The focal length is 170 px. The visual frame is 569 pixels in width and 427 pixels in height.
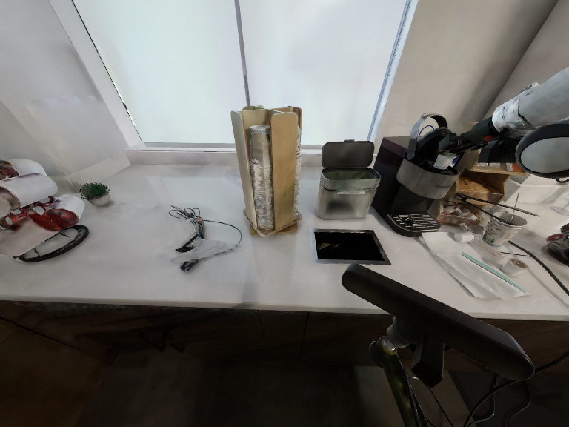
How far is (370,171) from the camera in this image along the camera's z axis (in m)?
0.787

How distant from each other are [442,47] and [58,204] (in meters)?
1.904

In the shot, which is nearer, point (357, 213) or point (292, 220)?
point (292, 220)

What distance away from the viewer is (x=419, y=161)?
659 mm

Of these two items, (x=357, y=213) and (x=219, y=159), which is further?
(x=219, y=159)

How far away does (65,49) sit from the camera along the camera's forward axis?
96.8 centimetres

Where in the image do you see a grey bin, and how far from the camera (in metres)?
[353,196], 0.748 metres

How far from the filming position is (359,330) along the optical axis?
2.162 ft

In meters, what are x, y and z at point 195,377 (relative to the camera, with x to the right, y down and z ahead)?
(-0.537, 0.987, 1.030)

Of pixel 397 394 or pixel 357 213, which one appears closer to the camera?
pixel 397 394

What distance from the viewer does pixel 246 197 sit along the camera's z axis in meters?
0.705

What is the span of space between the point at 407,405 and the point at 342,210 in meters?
0.651

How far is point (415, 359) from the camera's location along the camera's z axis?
6.80 inches

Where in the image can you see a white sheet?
(434, 242)

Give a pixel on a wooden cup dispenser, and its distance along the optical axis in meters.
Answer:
[287, 133], 0.522 meters

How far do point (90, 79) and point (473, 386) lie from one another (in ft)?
9.765

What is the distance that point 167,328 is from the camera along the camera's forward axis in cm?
73.0

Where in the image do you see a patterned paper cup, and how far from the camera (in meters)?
(494, 234), 0.673 meters

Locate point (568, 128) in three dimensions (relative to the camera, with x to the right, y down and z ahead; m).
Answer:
(0.459, -0.137, 0.277)

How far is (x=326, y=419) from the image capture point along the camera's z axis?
0.903m

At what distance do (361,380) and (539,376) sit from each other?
106.2cm
